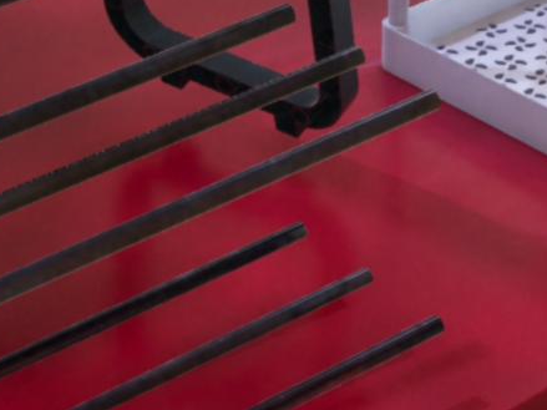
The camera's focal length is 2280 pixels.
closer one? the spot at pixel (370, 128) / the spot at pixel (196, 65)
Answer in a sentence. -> Checking the spot at pixel (370, 128) against the spot at pixel (196, 65), the one with less depth is the spot at pixel (370, 128).
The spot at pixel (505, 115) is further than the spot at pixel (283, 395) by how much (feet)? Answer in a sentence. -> Behind the spot at pixel (283, 395), at a greater camera distance, sits the spot at pixel (505, 115), by 1.1 ft.
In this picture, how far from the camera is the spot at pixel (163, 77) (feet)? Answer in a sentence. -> From where the picture was taken, the spot at pixel (163, 77) is about 5.4 ft away.
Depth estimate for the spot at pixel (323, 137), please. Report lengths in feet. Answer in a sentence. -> The depth of the spot at pixel (323, 137) is 4.0 ft.
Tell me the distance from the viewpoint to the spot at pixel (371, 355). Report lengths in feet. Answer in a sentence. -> In this image, the depth of the spot at pixel (371, 355) is roughly 4.3 ft.
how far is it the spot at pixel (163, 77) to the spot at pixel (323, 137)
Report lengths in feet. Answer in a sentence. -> The distance separating the spot at pixel (163, 77) and the spot at pixel (323, 137) is roughly 1.4 ft.
